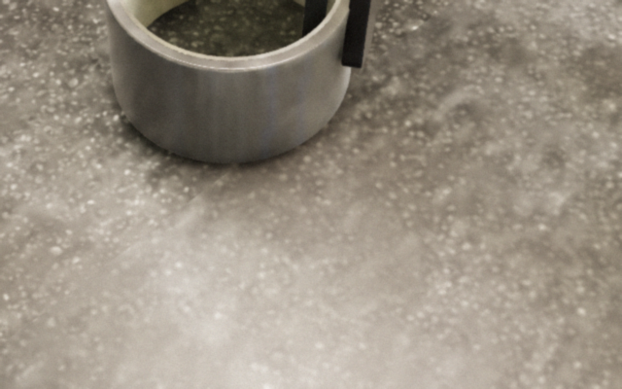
Depth to point x=246, y=338, please. [centimetres] Number only.
42.4
How far off is point x=449, y=145 from whoever took this picture, in centimetres? Number only.
46.4
Tell me how far into the scene point x=432, y=160 sits, measured from the camera. [centimetres] Number only.
46.1
Compute the depth of point x=207, y=4 in camera coordinates. [centimetres] Number only.
50.1
What's the camera depth reading for point x=8, y=212, in centimetres? Number only.
45.1
Estimate the camera's range to point x=163, y=382. [centimetres] Number only.
41.6
